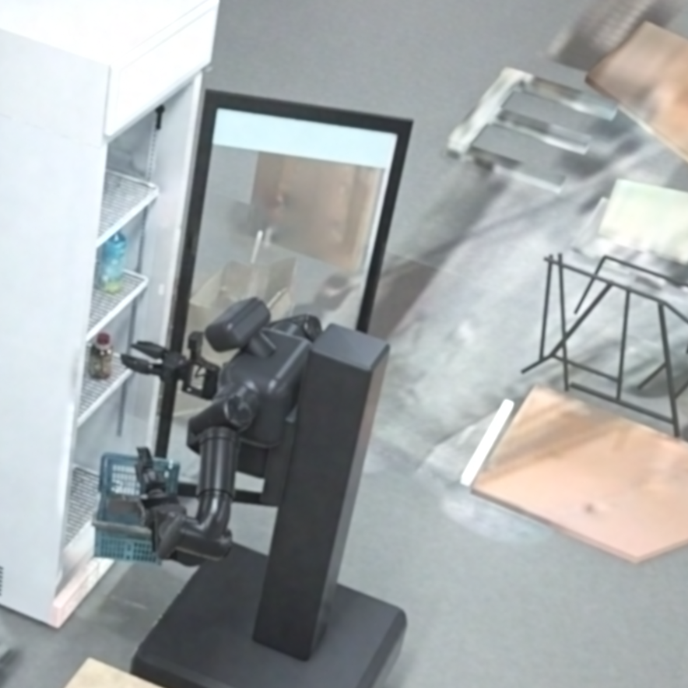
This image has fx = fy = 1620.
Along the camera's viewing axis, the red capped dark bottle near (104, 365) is 4.46 m out.
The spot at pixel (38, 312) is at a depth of 3.99 m.
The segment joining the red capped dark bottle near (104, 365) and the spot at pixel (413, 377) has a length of 1.73 m.
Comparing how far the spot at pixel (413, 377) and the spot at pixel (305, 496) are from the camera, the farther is the spot at pixel (413, 377).
